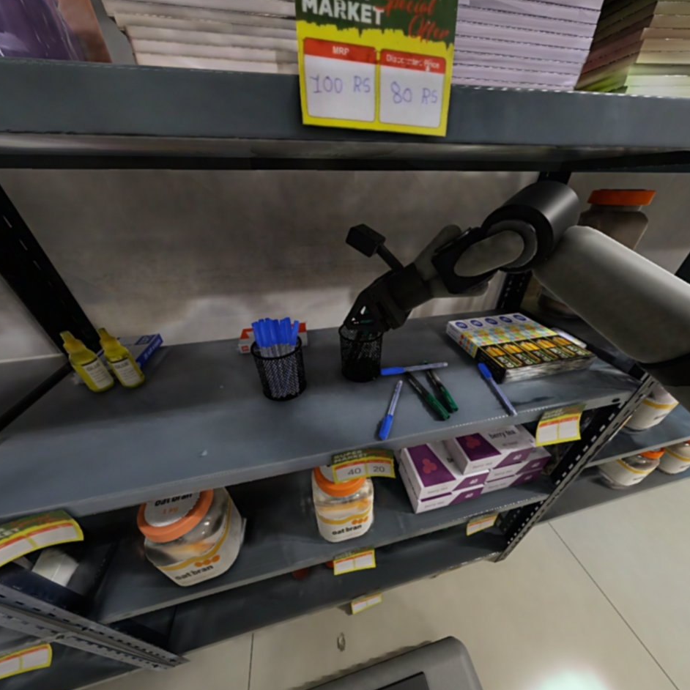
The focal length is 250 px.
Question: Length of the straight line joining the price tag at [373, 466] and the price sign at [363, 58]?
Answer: Around 44.4 cm, point to point.

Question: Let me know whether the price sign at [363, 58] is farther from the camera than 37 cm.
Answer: No.

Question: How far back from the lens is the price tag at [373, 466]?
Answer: Close to 39.4 cm.

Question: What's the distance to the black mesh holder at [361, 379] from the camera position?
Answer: Close to 49.4 cm.

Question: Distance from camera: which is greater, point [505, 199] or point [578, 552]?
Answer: Point [578, 552].

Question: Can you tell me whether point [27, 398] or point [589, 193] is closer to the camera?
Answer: Point [27, 398] is closer to the camera.

